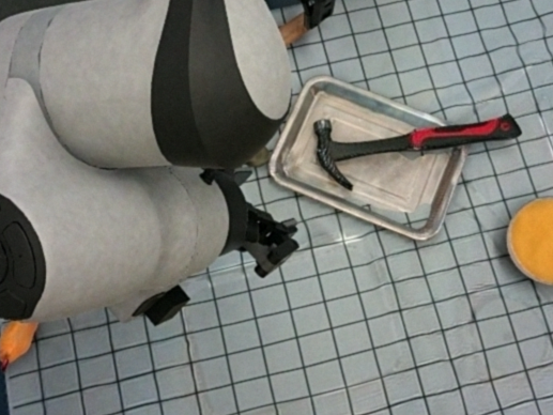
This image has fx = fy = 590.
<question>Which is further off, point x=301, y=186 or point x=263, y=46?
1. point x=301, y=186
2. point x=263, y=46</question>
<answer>1.</answer>
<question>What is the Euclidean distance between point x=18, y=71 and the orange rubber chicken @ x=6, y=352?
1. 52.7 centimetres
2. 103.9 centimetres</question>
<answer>1.</answer>
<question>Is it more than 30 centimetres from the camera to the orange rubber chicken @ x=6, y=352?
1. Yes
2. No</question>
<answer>1.</answer>
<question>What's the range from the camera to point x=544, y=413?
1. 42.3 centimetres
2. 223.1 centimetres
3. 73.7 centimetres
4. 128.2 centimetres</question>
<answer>3.</answer>
